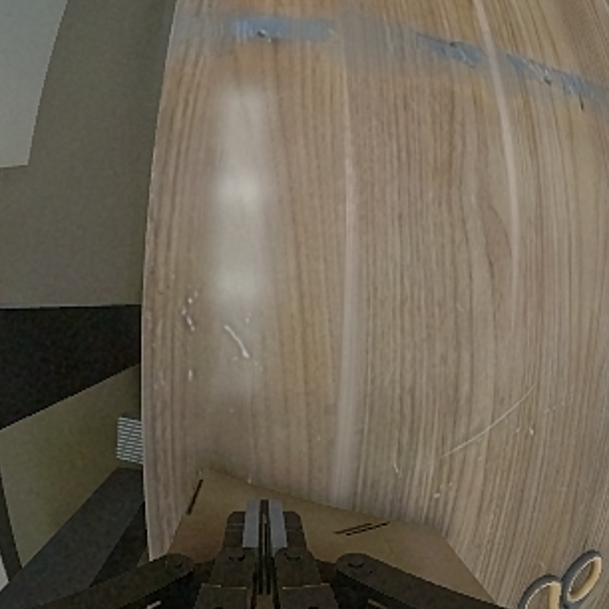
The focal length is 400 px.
Looking at this photo, what's the depth of the scissors at column 556, row 586 in metres? Roughly is fine.
Answer:
0.22
From this vantage point, how far off is the point at column 84, row 367 in metres? Roughly is fine.
Answer:
0.58
Tell me the distance from the camera to the point at column 492, row 520. Answer in metres. Roughly is fine.
Answer:
0.22
